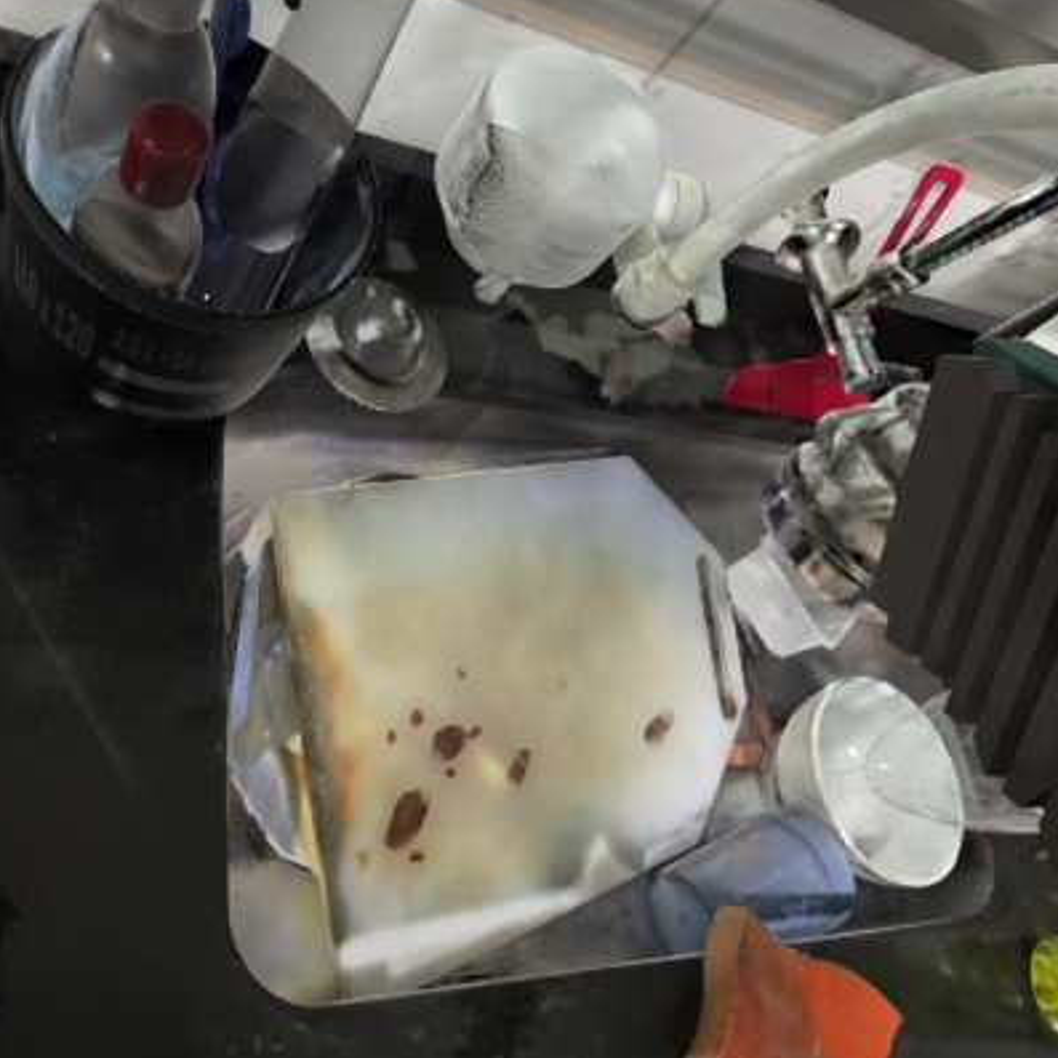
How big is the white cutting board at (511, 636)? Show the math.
Physical size ≈ 27.6 cm
Endpoints: (488, 471), (551, 919)
Apparent size = √((551 − 488)² + (919 − 471)²) = 452 px
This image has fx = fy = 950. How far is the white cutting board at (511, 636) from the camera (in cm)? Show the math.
Depth = focal length × physical size / apparent size = 950 × 27.6 / 452 = 58.0 cm
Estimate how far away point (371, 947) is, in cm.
50.7
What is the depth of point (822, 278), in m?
0.581
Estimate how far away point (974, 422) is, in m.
0.069
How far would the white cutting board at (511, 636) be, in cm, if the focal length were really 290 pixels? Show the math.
Depth = focal length × physical size / apparent size = 290 × 27.6 / 452 = 17.7 cm
